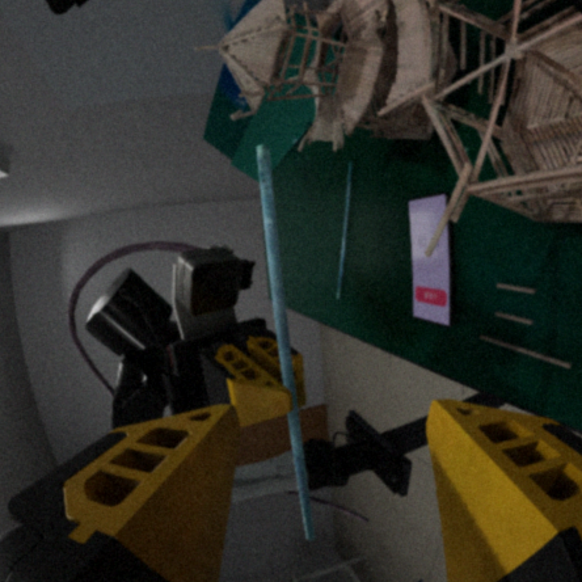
distance camera the wooden stick model @ [417, 46]
(Unit: centimetres) Roughly is fine. Format: JSON
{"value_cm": 19}
distance camera the glue stick @ [266, 203]
(Unit: centimetres) Roughly is fine. Format: JSON
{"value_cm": 18}
distance camera the point at [500, 421]
(Unit: centimetres) Roughly is fine. Format: JSON
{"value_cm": 6}
distance camera the point at [304, 108]
(Unit: centimetres) Roughly is fine. Format: JSON
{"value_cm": 62}
